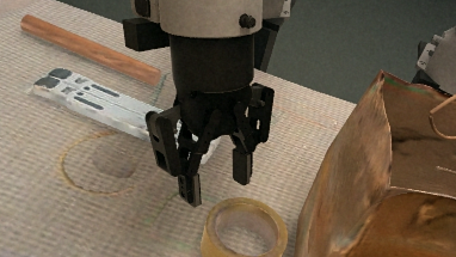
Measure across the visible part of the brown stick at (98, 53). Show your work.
Physical span ≈ 25.3 cm
Edge pixels: (21, 20), (159, 79)
Span in the image = √((159 − 21)² + (79 − 20)²) = 150 px
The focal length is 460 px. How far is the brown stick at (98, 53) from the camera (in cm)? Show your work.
Depth = focal length × physical span / span in the image = 460 × 25.3 / 150 = 77.6 cm
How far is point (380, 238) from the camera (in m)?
0.400
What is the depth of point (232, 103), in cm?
43.8
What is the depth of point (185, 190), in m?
0.450
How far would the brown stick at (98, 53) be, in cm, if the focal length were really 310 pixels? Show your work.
Depth = focal length × physical span / span in the image = 310 × 25.3 / 150 = 52.3 cm
